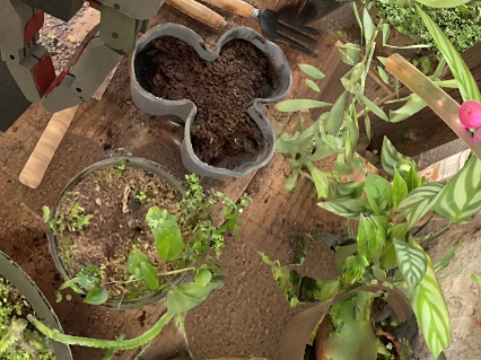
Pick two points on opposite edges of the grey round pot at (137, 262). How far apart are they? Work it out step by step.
Physical size ≈ 13.0 cm
Opposite edges: (133, 309), (152, 161)
Apparent size = sqrt((152 - 133)^2 + (309 - 161)^2) = 149 px
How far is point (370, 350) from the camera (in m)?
0.41
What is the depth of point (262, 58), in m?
0.52
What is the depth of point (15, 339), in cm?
27.4
